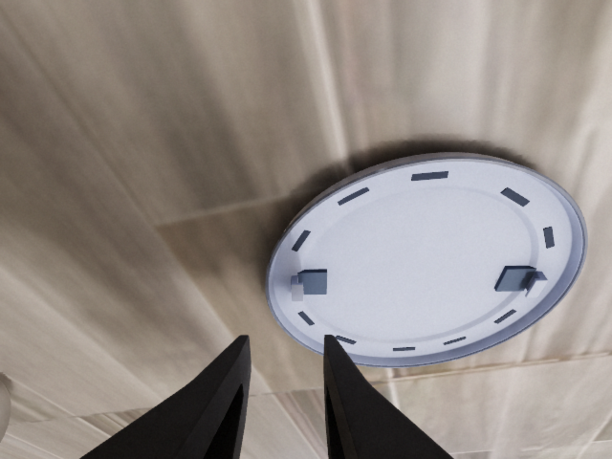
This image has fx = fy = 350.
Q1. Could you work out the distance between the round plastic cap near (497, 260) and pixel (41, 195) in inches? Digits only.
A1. 6.2

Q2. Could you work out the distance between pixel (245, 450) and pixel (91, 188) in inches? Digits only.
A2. 9.6

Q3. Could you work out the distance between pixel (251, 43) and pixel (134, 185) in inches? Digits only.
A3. 2.3

